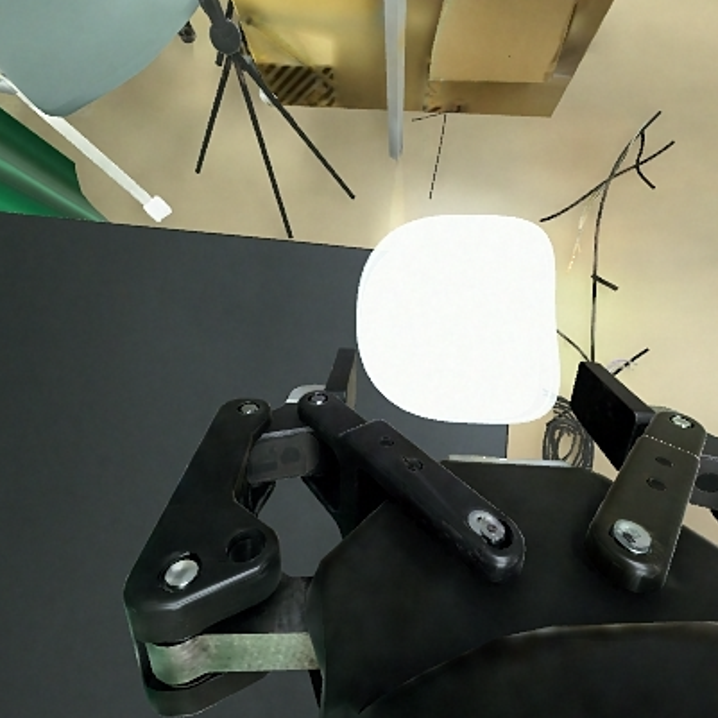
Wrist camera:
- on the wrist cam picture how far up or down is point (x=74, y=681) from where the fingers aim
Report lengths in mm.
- Down 316 millimetres.
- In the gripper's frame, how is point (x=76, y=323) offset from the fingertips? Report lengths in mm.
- Left 331 millimetres, down 58 millimetres, forward 188 millimetres.
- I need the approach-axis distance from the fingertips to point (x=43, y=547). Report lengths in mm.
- About 89 millimetres.
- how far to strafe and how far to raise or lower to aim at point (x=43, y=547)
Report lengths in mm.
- Left 328 millimetres, down 229 millimetres.
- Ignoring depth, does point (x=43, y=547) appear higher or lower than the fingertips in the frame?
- Lower.
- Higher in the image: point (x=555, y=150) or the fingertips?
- Point (x=555, y=150).
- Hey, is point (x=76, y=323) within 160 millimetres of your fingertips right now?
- No.
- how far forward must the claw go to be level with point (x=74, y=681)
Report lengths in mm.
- About 38 millimetres.
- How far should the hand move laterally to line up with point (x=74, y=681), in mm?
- Left 284 millimetres.
